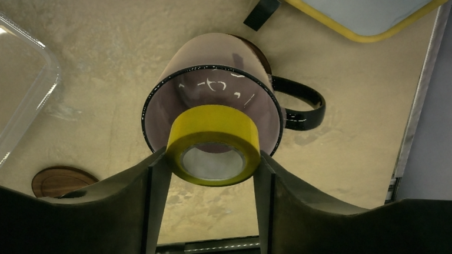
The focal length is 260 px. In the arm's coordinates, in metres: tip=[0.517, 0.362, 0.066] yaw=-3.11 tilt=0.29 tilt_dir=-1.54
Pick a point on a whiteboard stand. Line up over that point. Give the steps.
Whiteboard stand: at (261, 12)
Going straight down, the gripper lands at: (218, 75)
Gap right in the picture ≈ 0.028 m
Gap up in the picture ≈ 0.056 m
Picture right, in the arm's axes = (cos(yaw), sin(yaw)) = (cos(-3.11), sin(-3.11)) = (-1.000, -0.032)
Picture up, in the arm's axes = (-sin(yaw), cos(yaw)) = (0.032, -1.000)
Move = gap right × picture right + gap up × picture up = 0.028 × (-1.000, -0.032) + 0.056 × (0.032, -1.000) = (-0.026, -0.057) m
New position = tip + move = (0.517, 0.362) + (-0.026, -0.057) = (0.491, 0.305) m
Length of the move = √((-0.026)² + (-0.057)²) = 0.063 m
Lined up before moving (within 0.02 m)? 0.063 ≥ 0.02, so no
